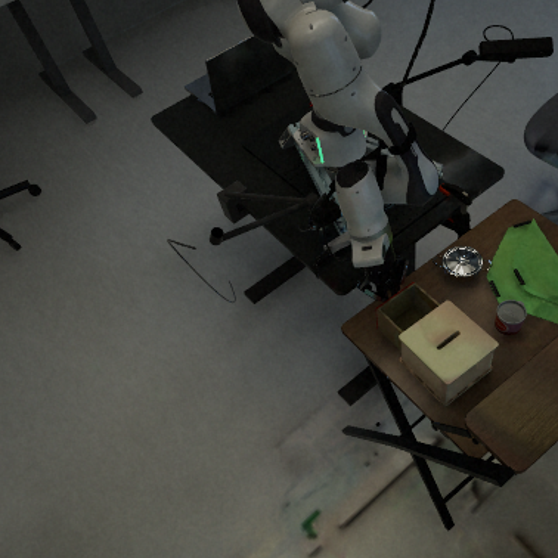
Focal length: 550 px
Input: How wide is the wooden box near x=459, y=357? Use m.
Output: Probably around 0.18 meters.
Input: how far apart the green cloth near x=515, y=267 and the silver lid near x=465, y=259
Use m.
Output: It's about 0.13 meters.
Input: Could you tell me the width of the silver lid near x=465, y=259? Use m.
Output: It's about 0.10 meters across.
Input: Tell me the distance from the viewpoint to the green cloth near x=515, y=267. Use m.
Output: The depth is 1.39 meters.
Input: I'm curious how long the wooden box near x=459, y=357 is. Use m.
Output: About 0.27 meters.
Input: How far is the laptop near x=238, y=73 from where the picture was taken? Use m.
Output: Roughly 1.72 meters.
